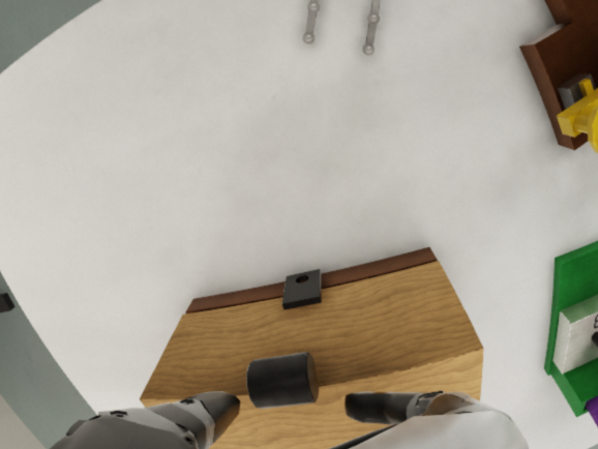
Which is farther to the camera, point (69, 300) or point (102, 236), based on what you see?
point (69, 300)

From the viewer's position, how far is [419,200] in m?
0.218

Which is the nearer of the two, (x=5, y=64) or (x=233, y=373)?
(x=233, y=373)

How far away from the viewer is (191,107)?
8.09 inches

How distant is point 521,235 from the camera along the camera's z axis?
8.75 inches

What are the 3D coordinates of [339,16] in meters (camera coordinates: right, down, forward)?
(0.025, -0.114, 0.182)

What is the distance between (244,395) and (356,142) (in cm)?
14.6

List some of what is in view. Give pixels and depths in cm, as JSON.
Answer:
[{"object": "beam", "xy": [594, 103], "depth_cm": 14.4}]

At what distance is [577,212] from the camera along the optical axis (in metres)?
0.214

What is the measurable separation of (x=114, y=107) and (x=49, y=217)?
0.108 meters

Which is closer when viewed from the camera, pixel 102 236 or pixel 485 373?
pixel 102 236

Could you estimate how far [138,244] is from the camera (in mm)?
242

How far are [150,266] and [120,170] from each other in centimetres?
7.1

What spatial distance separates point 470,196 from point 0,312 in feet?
5.770

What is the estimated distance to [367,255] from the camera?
0.233 meters

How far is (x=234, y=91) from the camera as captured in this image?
201 mm

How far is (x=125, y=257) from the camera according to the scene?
0.808ft

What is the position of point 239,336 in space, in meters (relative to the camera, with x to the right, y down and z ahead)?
(-0.032, 0.062, 0.197)
